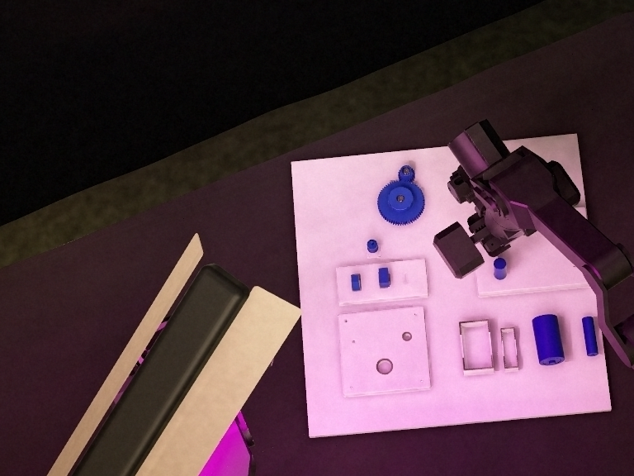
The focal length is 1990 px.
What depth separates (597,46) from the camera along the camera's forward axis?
2.703 meters

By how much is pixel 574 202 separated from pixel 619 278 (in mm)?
325

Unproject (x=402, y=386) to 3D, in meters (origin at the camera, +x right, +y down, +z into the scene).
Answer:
(0.109, 0.189, 2.535)

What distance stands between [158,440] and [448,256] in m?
0.648

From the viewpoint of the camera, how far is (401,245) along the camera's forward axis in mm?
2616

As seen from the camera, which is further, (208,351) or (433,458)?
(433,458)

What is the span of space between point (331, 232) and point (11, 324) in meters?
0.441

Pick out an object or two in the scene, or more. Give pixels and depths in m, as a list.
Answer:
- small blue cylinder (587,326): 2.536 m
- large blue gear (407,213): 2.621 m
- large blue cylinder (552,347): 2.510 m
- light stand (228,323): 1.852 m

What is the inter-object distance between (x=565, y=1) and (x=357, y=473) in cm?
143.7

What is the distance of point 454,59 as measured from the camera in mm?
3658

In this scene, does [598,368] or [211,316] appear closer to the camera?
[211,316]

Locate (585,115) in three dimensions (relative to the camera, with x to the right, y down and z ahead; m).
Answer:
(0.360, -0.164, 2.667)

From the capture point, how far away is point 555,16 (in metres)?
3.672

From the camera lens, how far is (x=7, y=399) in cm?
259.7

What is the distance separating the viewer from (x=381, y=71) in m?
3.664

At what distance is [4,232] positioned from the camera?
11.868 feet

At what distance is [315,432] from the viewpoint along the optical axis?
2533 millimetres

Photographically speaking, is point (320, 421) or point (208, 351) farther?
point (320, 421)
